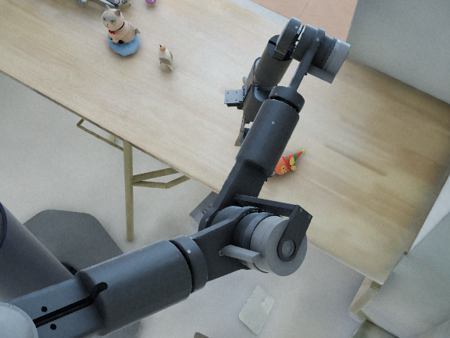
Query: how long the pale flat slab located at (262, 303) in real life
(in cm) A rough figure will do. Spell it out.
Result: eleven centimetres
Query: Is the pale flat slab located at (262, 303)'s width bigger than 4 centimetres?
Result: yep
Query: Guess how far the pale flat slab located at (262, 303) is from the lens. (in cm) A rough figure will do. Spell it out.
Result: two hundred one centimetres
